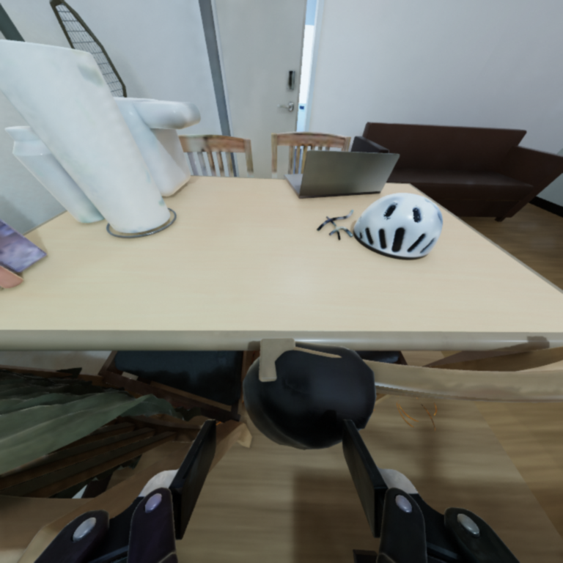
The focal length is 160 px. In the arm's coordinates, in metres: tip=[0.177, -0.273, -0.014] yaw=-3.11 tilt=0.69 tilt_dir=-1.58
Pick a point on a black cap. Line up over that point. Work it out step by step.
Black cap: pixel (342, 390)
Spot straight below the gripper: (278, 420)
Offset right in the picture ≈ 0.048 m
Offset up in the picture ≈ 0.019 m
Picture right, in the arm's axes = (cos(yaw), sin(yaw)) = (cos(-3.11), sin(-3.11)) = (-1.000, -0.032)
Picture up, in the arm's axes = (-sin(yaw), cos(yaw)) = (0.032, -1.000)
Move = offset right * picture right + offset up * picture up = 0.048 * (-1.000, -0.032) + 0.019 * (0.032, -1.000) = (-0.047, -0.021) m
New position = tip + move = (0.177, -0.273) + (-0.047, -0.021) = (0.130, -0.294) m
Distance to move = sqrt((-0.047)^2 + (-0.021)^2) = 0.051 m
Already lined up (within 0.02 m)? 0.051 >= 0.02, so no
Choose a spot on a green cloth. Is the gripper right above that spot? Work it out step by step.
Green cloth: pixel (53, 423)
Spot straight below the gripper: (278, 420)
Offset right in the picture ≈ -0.209 m
Offset up in the picture ≈ -0.001 m
Picture right, in the arm's axes = (cos(yaw), sin(yaw)) = (cos(-3.11), sin(-3.11)) = (-1.000, -0.032)
Picture up, in the arm's axes = (-sin(yaw), cos(yaw)) = (0.032, -1.000)
Move = offset right * picture right + offset up * picture up = -0.209 * (-1.000, -0.032) + (-0.001) * (0.032, -1.000) = (0.209, 0.008) m
New position = tip + move = (0.177, -0.273) + (0.209, 0.008) = (0.386, -0.265) m
Distance to move = sqrt(0.209^2 + 0.008^2) = 0.209 m
Lined up (within 0.02 m)? 0.209 >= 0.02, so no
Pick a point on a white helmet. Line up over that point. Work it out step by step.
White helmet: pixel (406, 213)
Spot straight below the gripper: (278, 420)
Offset right in the picture ≈ 0.271 m
Offset up in the picture ≈ 0.343 m
Picture right, in the arm's axes = (cos(yaw), sin(yaw)) = (cos(-3.11), sin(-3.11)) = (-1.000, -0.032)
Picture up, in the arm's axes = (-sin(yaw), cos(yaw)) = (0.032, -1.000)
Move = offset right * picture right + offset up * picture up = 0.271 * (-1.000, -0.032) + 0.343 * (0.032, -1.000) = (-0.260, -0.352) m
New position = tip + move = (0.177, -0.273) + (-0.260, -0.352) = (-0.083, -0.625) m
Distance to move = sqrt((-0.260)^2 + (-0.352)^2) = 0.438 m
Already lined up (within 0.02 m)? 0.438 >= 0.02, so no
